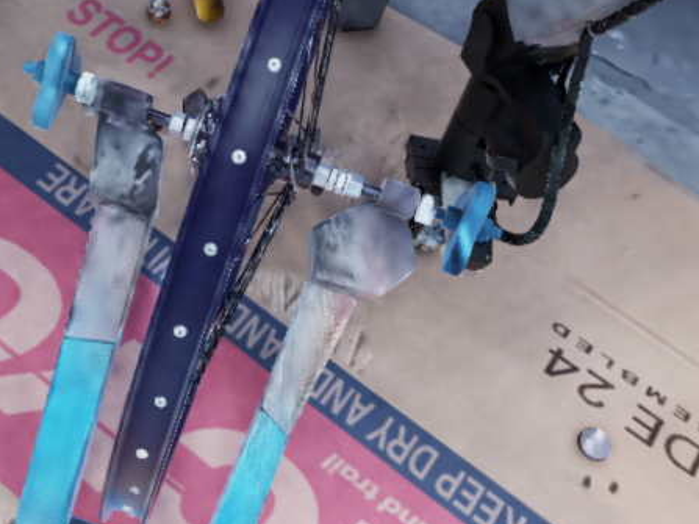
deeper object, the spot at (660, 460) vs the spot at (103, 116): The spot at (660, 460).
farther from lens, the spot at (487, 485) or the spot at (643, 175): The spot at (643, 175).
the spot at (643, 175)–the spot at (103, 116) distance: 68 cm.
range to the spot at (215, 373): 92 cm.
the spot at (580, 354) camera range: 104 cm.
